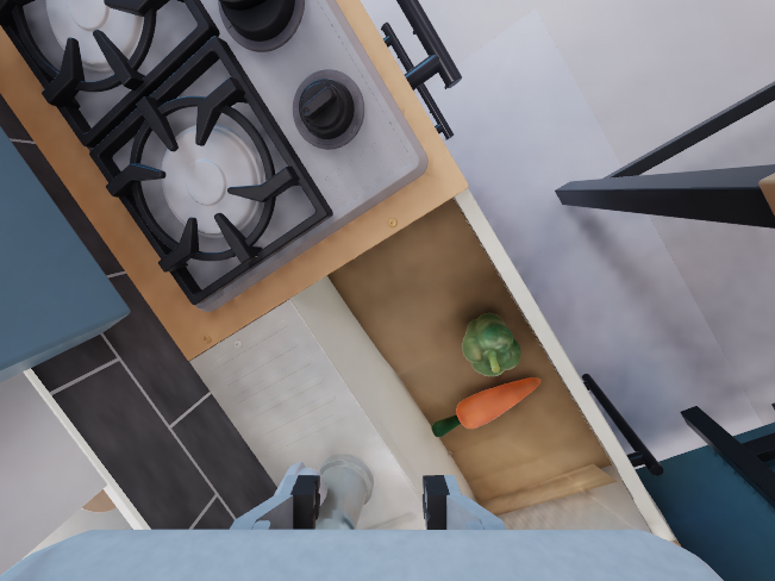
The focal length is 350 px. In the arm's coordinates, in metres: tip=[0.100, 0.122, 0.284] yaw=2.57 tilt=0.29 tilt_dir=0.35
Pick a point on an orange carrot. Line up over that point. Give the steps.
Orange carrot: pixel (485, 411)
Spot straight below the gripper: (412, 325)
Gap right in the picture ≈ 0.075 m
Gap up in the picture ≈ -0.076 m
Picture right, in the arm's axes = (cos(yaw), sin(yaw)) = (cos(2.57), sin(2.57)) = (-0.841, 0.541)
Picture up, in the arm's axes = (-sin(yaw), cos(yaw)) = (-0.541, -0.841)
Move = gap right × picture right + gap up × picture up = 0.075 × (-0.841, 0.541) + (-0.076) × (-0.541, -0.841) = (-0.022, 0.104) m
Target = tip + move = (0.100, 0.122) + (-0.022, 0.104) = (0.078, 0.226) m
Length of the move = √((-0.022)² + 0.104²) = 0.106 m
Lined up before moving (within 0.02 m)? 0.106 ≥ 0.02, so no
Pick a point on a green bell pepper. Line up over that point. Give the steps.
Green bell pepper: pixel (486, 358)
Spot straight below the gripper: (412, 325)
Gap right in the picture ≈ 0.070 m
Gap up in the picture ≈ -0.009 m
Picture right, in the arm's axes = (cos(yaw), sin(yaw)) = (cos(2.57), sin(2.57)) = (-0.841, 0.541)
Picture up, in the arm's axes = (-sin(yaw), cos(yaw)) = (-0.541, -0.841)
Move = gap right × picture right + gap up × picture up = 0.070 × (-0.841, 0.541) + (-0.009) × (-0.541, -0.841) = (-0.054, 0.045) m
Target = tip + move = (0.100, 0.122) + (-0.054, 0.045) = (0.046, 0.167) m
Length of the move = √((-0.054)² + 0.045²) = 0.070 m
Lined up before moving (within 0.02 m)? 0.070 ≥ 0.02, so no
